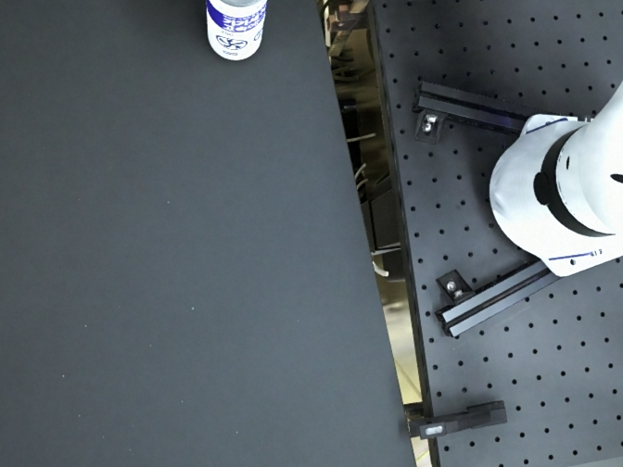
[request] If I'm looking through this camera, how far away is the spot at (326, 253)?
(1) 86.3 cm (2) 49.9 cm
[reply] 1
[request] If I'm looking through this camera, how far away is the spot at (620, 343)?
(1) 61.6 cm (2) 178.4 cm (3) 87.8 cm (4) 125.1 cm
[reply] 3
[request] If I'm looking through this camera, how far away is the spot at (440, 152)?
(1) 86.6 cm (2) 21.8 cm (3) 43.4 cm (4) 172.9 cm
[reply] 1
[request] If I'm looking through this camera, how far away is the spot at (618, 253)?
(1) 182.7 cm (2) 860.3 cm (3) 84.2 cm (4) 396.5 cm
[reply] 3
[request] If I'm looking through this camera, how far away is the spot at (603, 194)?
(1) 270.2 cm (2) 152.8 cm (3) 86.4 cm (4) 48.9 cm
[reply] 4
